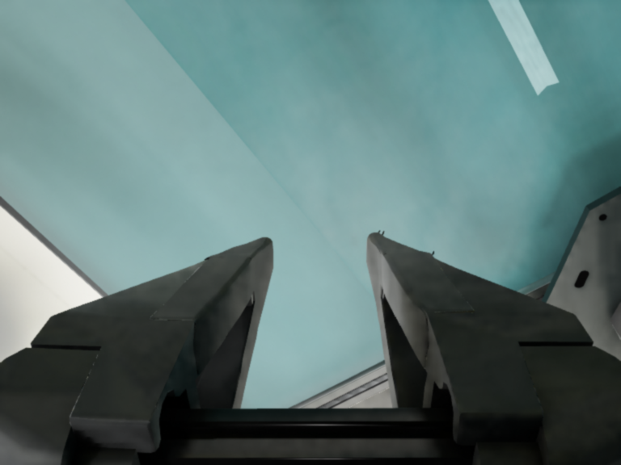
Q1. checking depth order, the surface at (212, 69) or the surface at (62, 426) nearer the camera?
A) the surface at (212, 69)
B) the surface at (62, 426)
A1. B)

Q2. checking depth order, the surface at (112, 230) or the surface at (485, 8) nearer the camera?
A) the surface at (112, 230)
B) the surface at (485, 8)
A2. B)

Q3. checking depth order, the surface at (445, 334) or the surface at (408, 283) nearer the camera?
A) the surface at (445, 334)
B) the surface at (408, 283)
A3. A)

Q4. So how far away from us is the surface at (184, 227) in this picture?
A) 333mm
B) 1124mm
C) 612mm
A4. A)

